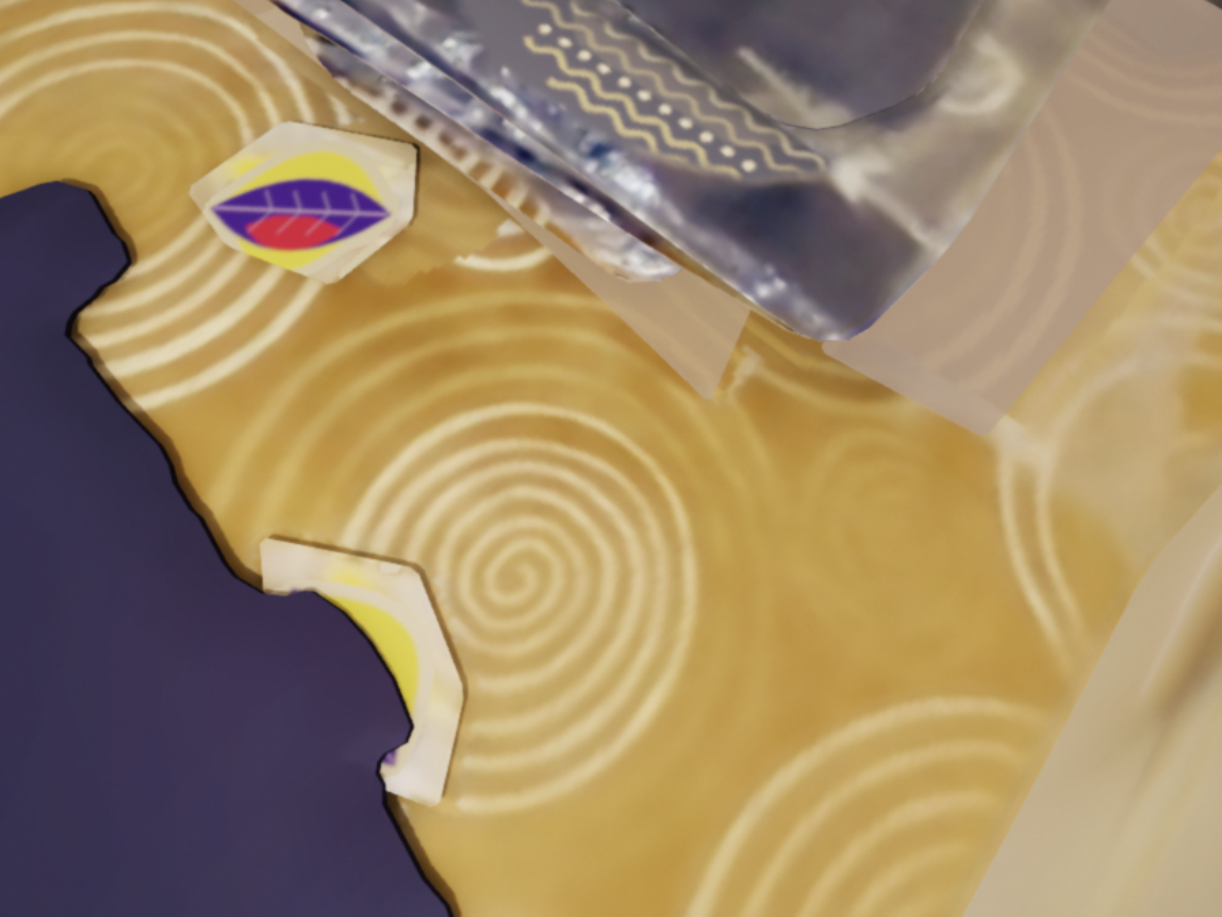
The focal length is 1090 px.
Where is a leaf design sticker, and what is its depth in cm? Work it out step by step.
Position in the image: (346, 211)
Edge pixels: (197, 181), (409, 221)
Span in pixels = √((409 − 197)² + (221 − 181)²) = 216 px
Actual span ≈ 7.0 cm
Depth = focal length × actual span / span in pixels = 1090 × 7.0 / 216 = 35.3 cm
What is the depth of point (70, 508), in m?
0.31
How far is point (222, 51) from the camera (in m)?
0.38
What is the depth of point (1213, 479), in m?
0.39
